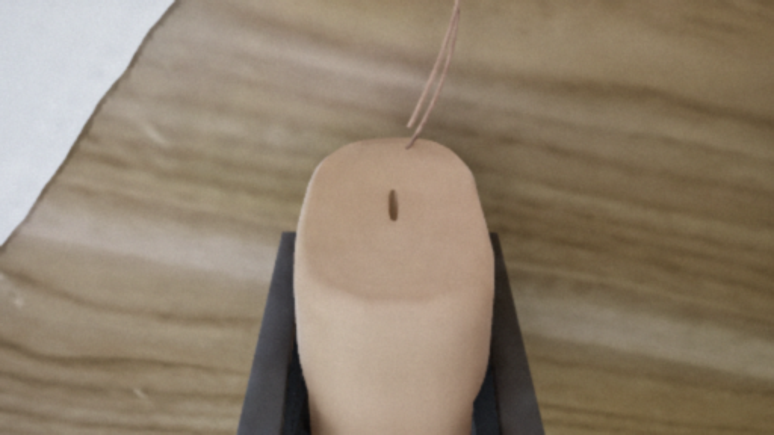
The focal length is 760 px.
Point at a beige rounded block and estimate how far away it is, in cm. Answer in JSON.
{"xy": [399, 268], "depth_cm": 10.1}
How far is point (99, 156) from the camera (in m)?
0.170
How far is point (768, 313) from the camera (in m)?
0.214
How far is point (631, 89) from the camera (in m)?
0.179
